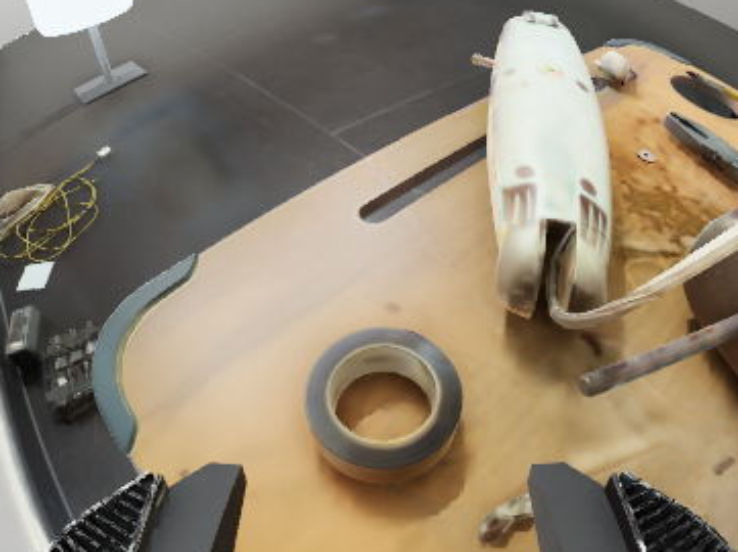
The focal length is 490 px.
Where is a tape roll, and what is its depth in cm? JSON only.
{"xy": [405, 356], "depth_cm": 18.0}
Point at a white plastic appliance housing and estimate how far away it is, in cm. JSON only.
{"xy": [538, 221], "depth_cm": 18.4}
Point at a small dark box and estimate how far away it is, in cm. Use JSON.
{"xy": [27, 336], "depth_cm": 72.4}
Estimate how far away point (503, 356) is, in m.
0.197
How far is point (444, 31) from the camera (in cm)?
164.8
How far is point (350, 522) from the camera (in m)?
0.156
